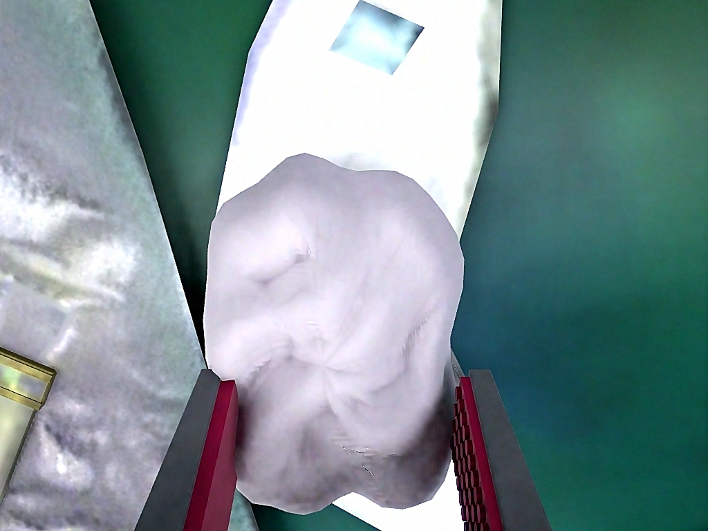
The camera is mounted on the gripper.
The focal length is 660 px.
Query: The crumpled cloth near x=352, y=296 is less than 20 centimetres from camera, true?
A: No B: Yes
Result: B
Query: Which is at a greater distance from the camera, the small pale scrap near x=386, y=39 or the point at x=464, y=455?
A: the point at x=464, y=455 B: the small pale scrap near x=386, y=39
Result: B
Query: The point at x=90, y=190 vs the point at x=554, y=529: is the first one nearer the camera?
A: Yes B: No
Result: A
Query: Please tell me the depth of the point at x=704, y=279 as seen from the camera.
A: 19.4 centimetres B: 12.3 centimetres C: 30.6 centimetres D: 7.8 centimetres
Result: A
